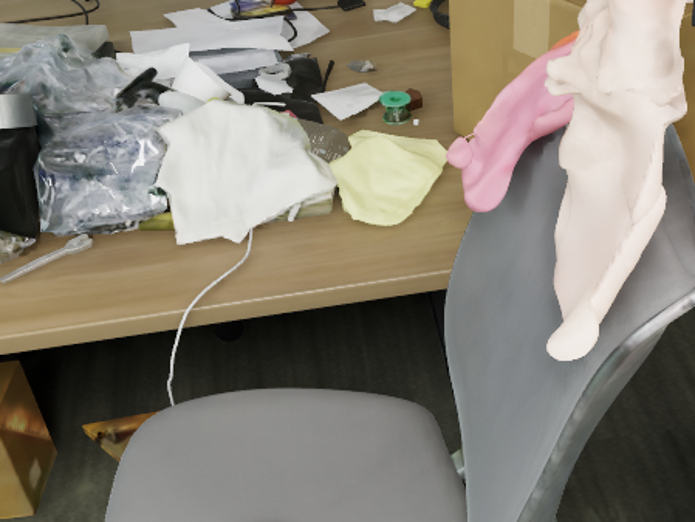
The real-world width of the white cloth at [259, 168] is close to 0.2 m.
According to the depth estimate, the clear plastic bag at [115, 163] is 1.5 m from the camera.
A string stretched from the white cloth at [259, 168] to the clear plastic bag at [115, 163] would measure 0.2 m.
